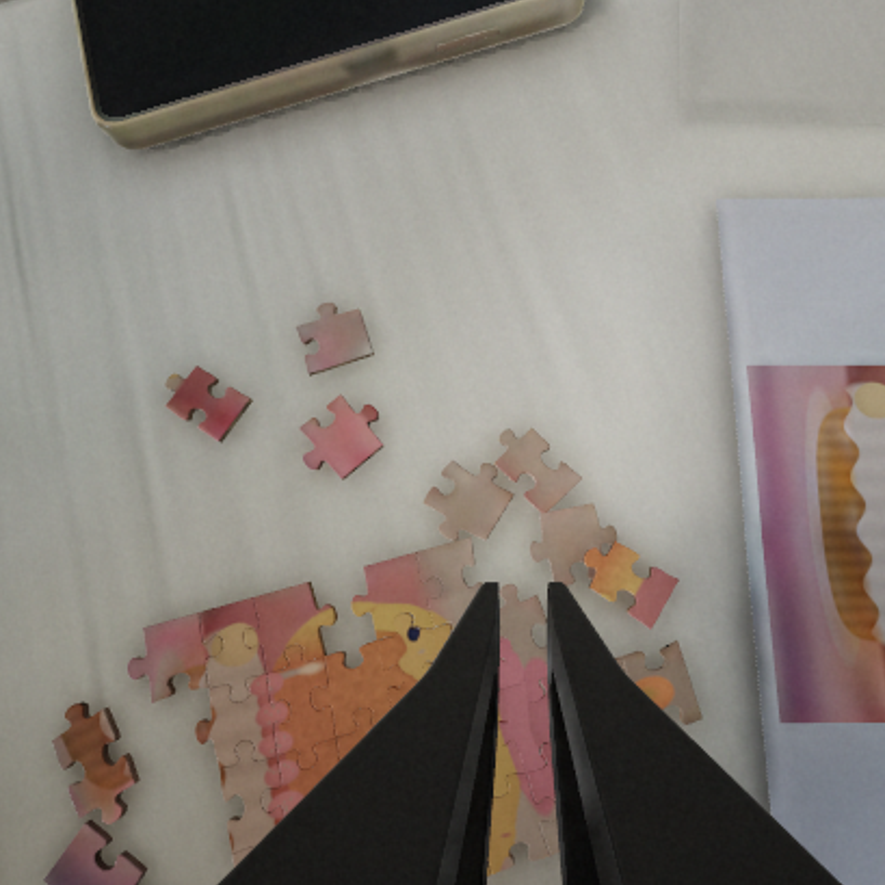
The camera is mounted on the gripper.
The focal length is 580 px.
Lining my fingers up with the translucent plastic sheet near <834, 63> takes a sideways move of 10cm right.
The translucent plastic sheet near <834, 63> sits 19cm from the camera.
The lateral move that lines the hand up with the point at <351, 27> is 5cm left.
